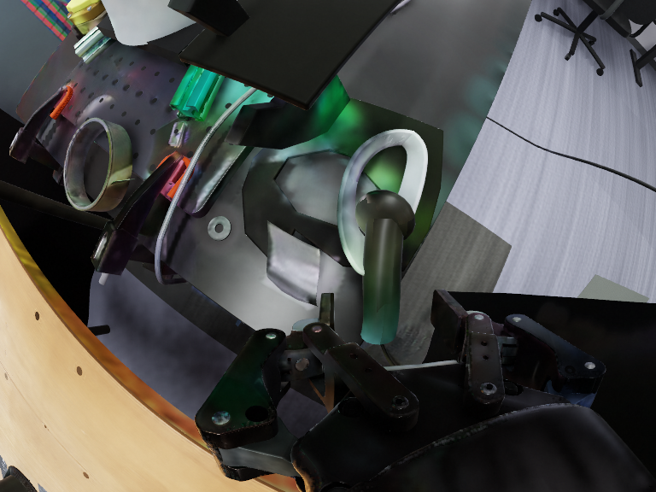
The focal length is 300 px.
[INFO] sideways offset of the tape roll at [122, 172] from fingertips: Left: 198 millimeters.
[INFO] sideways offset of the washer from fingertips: Left: 118 millimeters.
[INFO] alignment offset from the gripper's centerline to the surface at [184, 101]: Left: 143 millimeters, then up: 140 millimeters.
